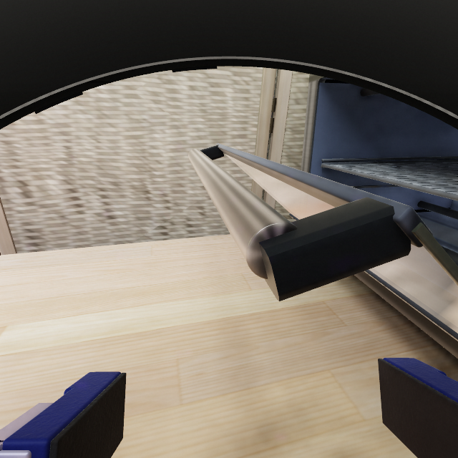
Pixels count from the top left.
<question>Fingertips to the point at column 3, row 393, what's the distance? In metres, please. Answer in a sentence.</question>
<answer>Right now, the point at column 3, row 393 is 0.18 metres from the gripper tips.</answer>
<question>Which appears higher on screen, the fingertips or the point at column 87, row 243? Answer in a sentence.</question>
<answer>In the image, the point at column 87, row 243 appears higher than the fingertips.</answer>
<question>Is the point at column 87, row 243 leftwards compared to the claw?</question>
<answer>Yep</answer>
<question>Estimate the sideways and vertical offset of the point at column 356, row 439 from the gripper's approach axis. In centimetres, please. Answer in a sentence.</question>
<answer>In gripper coordinates, pointing the fingers straight at the point at column 356, row 439 calls for a shift of 6 centimetres right and 5 centimetres down.</answer>
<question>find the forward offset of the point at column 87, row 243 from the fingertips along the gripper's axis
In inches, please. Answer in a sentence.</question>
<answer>Looking down the gripper's axis, the fingertips are behind the point at column 87, row 243 by 12 inches.</answer>
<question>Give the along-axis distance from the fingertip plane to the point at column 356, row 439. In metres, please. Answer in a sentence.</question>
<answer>In the pointing direction, the distance still to close between the jaws and the point at column 356, row 439 is 0.07 metres.</answer>
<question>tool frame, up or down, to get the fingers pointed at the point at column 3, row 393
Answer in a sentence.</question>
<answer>For pointing at the point at column 3, row 393, the required vertical shift in the end effector's frame is down.</answer>
